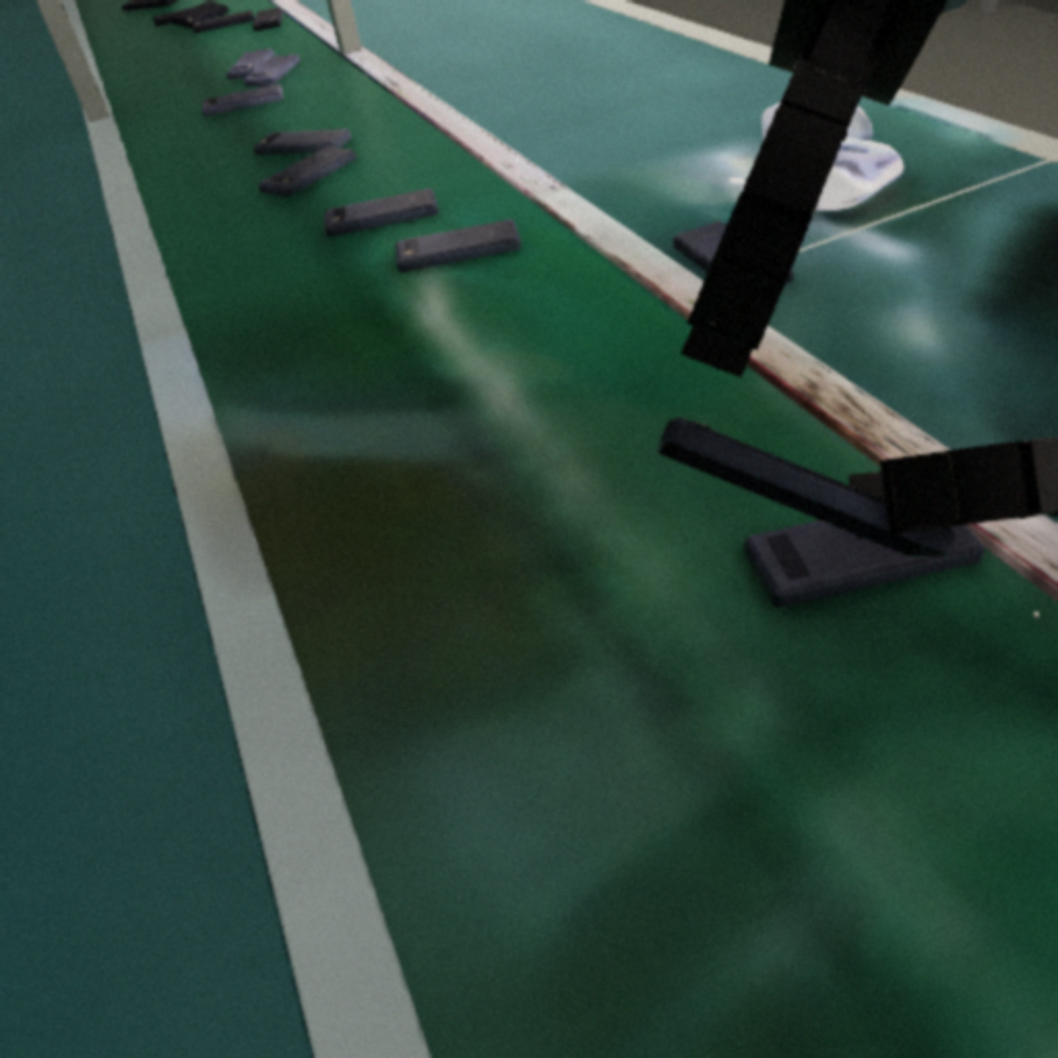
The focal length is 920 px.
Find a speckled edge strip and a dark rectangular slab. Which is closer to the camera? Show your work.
Speckled edge strip: at (453, 122), depth ~ 110.6 cm
Dark rectangular slab: at (682, 441), depth ~ 34.5 cm
Compare the depths: 34.5 < 110.6
Closer to the camera: dark rectangular slab
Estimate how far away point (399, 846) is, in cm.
40.3
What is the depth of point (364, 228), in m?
0.908
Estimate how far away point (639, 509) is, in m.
0.546
